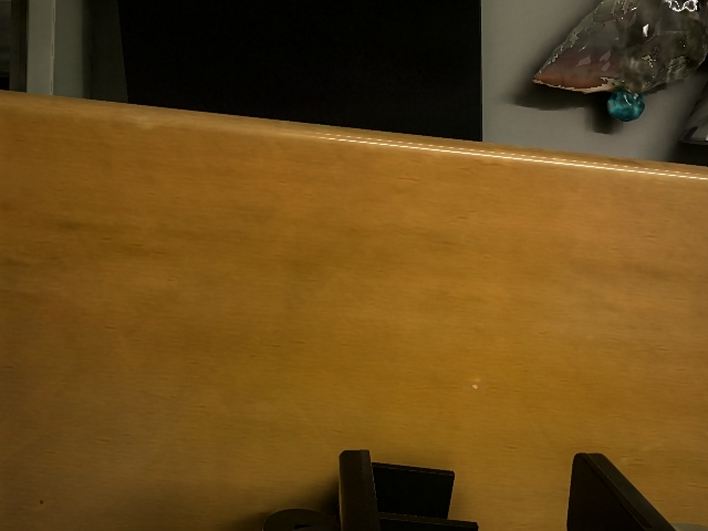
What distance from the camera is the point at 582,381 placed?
21.2cm

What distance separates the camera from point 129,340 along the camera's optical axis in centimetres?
20.1

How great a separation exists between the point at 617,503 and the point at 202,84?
0.230 meters

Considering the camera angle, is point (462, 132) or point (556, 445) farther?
point (462, 132)

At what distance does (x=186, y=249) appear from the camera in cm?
19.7

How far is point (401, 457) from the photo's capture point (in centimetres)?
21.3

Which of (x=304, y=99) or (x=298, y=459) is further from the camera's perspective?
(x=304, y=99)

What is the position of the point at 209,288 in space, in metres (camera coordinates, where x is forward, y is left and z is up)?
(0.200, 0.041, -0.006)

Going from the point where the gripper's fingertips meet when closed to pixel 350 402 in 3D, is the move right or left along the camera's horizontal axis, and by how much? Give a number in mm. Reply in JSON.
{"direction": "left", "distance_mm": 28}

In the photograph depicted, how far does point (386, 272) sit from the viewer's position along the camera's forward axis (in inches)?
7.96

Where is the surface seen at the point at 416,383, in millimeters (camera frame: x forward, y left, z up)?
(209, -19, -35)

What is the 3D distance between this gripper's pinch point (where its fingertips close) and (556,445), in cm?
6.3

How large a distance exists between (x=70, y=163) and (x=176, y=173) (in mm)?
28

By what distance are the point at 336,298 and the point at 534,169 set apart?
0.220 feet

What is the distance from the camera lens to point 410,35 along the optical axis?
297 mm

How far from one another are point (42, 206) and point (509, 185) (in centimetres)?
13.0

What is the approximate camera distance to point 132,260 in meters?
0.197

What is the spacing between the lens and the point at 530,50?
33.7cm

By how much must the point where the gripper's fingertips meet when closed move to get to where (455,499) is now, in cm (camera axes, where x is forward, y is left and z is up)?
(5.3, -0.4, -2.1)

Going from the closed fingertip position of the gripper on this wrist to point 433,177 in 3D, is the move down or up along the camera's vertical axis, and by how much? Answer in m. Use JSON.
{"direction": "up", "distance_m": 0.075}

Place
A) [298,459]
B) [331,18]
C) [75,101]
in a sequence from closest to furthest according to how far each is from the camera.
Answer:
1. [75,101]
2. [298,459]
3. [331,18]

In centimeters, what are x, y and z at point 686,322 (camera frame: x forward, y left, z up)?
(21.1, -10.0, -1.7)

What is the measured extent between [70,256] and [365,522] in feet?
0.382

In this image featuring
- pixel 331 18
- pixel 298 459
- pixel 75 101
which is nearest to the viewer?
pixel 75 101

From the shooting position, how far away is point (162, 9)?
11.32 inches

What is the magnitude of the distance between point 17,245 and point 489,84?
0.753ft

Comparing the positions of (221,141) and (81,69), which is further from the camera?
(81,69)
